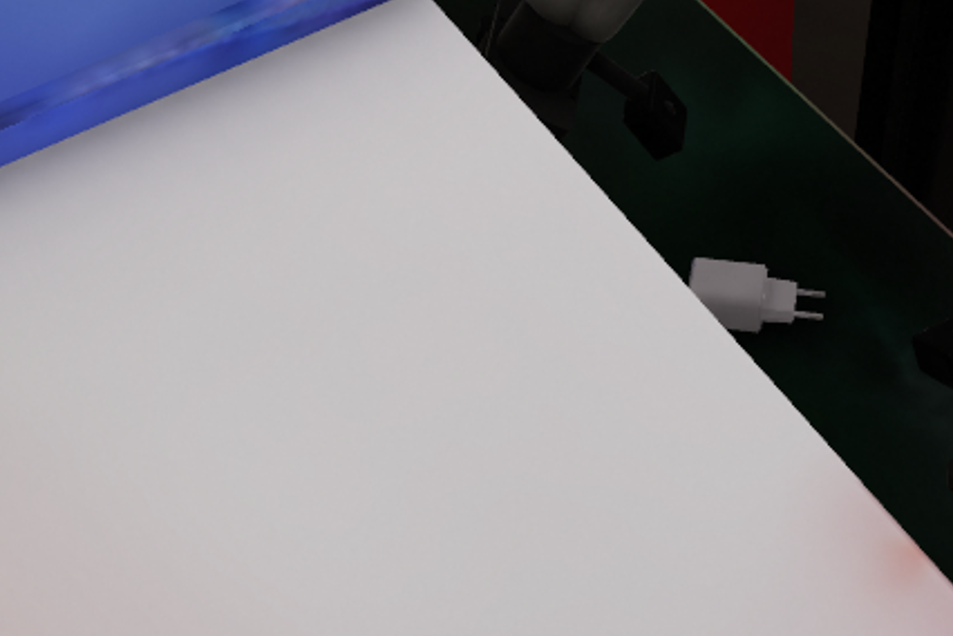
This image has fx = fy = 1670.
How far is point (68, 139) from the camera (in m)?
0.653
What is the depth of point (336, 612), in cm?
50.2
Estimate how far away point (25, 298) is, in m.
0.600
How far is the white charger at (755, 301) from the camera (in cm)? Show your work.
Real span ≈ 4.4 cm
Edges: (752, 330), (759, 264)
Span in pixels = √((759 − 752)² + (330 − 264)²) = 66 px
Depth = focal length × real span / span in pixels = 1670 × 4.4 / 66 = 111.3 cm
